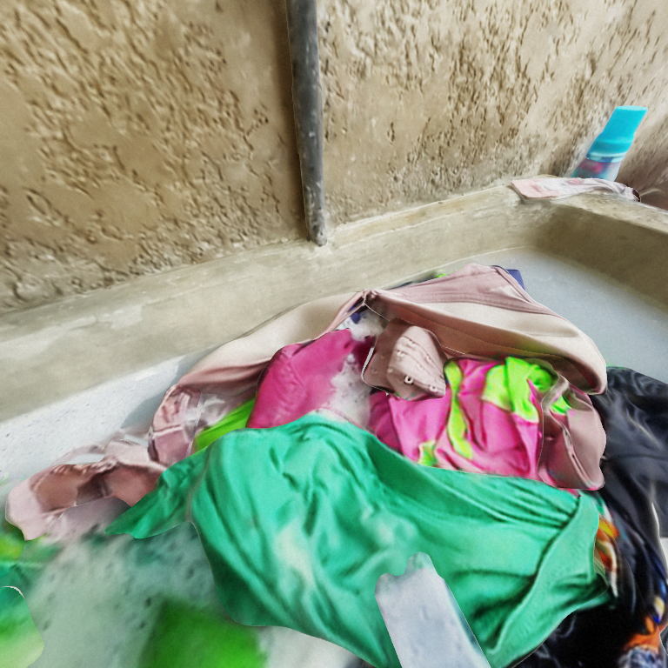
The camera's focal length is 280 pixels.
the concrete sink basin at (585, 230) depth from viewpoint (meters) ... 0.384
estimated depth of the emerald green garment at (325, 537) (meters) ... 0.151
closer: the pale pink cloth at (566, 185) or the grey pipe at (310, 68) ... grey pipe
nearest pick (point (19, 503), point (667, 571)) ... point (667, 571)
line length the emerald green garment at (325, 537) to point (30, 309) (meters) ... 0.306
point (384, 302) z-depth (meters) ... 0.279
which farther point (30, 309) or point (279, 487) ... point (30, 309)
depth gap point (2, 348) vs point (626, 637) (meters) ... 0.100
